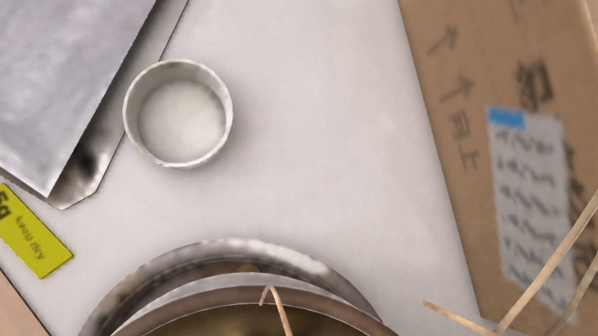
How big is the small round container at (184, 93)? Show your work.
Real size ≈ 8.6 cm
Opposite edges: (126, 94), (229, 131)
Apparent size = sqrt((229 - 126)^2 + (131 - 94)^2) = 109 px
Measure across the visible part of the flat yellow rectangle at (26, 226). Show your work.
Real size ≈ 3.4 cm
Opposite edges: (7, 245), (37, 216)
Apparent size = sqrt((37 - 7)^2 + (245 - 216)^2) = 42 px
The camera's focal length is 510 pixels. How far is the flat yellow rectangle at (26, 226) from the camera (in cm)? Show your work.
Distance = focal length * real size / apparent size = 510 * 3.4 / 42 = 41.3 cm
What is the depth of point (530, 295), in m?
0.118
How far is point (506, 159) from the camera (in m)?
0.352
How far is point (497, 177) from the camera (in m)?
0.369
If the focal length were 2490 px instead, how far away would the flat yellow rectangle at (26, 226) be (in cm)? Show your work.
Distance = focal length * real size / apparent size = 2490 * 3.4 / 42 = 201.6 cm
